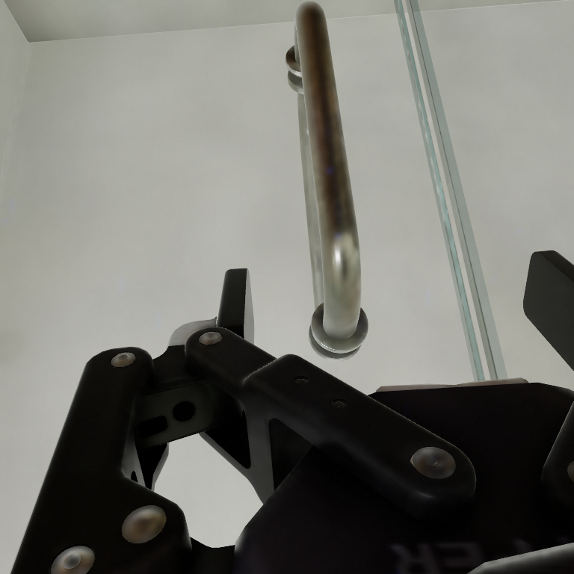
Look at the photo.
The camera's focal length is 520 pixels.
measured depth of the spot at (205, 402): 0.116 m.
nearer to lens (the spot at (110, 533) / the spot at (329, 89)): The spot at (110, 533).
the spot at (572, 476) camera range: 0.072 m.
